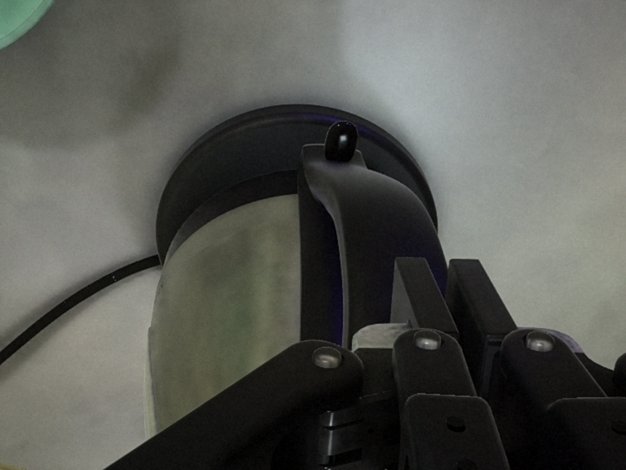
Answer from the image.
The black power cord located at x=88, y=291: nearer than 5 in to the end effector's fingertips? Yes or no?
no
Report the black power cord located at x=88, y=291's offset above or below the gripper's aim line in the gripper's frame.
Move 4.7 in down.
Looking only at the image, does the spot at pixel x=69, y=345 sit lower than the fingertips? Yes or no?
Yes.
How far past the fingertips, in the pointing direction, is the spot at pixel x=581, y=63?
8.9 in or so.
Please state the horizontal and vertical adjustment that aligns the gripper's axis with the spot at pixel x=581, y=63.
Move 4.4 in right and 0.7 in up.
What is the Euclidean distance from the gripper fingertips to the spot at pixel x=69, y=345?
Estimated at 14.1 in.
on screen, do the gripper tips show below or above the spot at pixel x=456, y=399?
In the picture, the gripper tips are above the spot at pixel x=456, y=399.
